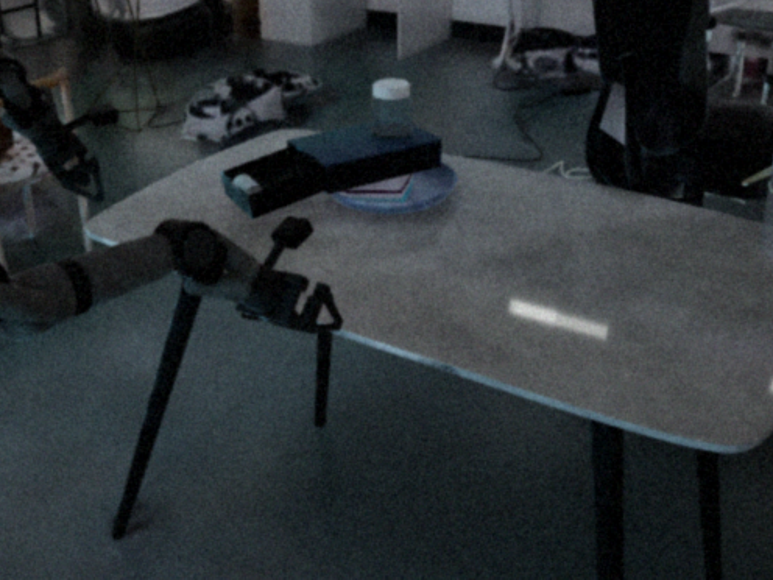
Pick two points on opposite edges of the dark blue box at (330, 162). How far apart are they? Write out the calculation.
True size: about 40.0 cm
Edges: (224, 192), (432, 134)
Apparent size = sqrt((432 - 224)^2 + (192 - 134)^2) = 216 px
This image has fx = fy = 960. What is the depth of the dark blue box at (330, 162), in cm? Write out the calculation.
Distance from the camera = focal length * true size / apparent size = 960 * 40.0 / 216 = 177.8 cm
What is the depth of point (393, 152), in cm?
171.7
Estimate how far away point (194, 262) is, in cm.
113.2
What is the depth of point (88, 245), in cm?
320.3
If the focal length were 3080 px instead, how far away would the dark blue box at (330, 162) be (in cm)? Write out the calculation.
Distance from the camera = focal length * true size / apparent size = 3080 * 40.0 / 216 = 570.4 cm
